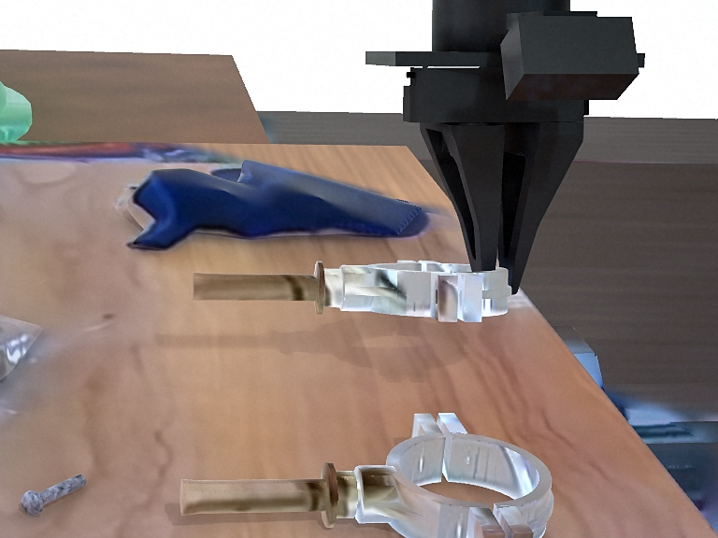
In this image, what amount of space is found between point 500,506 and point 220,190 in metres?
0.368

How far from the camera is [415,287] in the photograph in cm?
60.0

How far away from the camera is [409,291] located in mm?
601

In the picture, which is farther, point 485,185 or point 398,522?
point 485,185

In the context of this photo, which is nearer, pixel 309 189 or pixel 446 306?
pixel 446 306

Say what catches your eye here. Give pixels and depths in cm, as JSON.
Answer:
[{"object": "dark blue cloth", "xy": [242, 202], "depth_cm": 81.8}, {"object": "mottled grey bolt", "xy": [38, 500], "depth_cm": 50.3}]

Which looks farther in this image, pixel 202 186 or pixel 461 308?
pixel 202 186

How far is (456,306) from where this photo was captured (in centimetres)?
58.1

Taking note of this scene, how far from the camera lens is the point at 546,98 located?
1.778 feet

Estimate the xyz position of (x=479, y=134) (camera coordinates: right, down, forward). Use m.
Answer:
(0.047, -0.053, 0.589)

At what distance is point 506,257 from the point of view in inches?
25.14

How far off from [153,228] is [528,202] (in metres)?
0.265

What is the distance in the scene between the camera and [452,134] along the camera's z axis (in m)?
0.591

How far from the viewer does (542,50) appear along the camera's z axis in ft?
1.713

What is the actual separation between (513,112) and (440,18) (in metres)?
0.050

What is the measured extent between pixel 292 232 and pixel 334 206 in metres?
0.029

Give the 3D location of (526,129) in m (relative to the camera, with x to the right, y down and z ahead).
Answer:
(0.069, -0.057, 0.613)

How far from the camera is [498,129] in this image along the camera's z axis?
59.0 cm
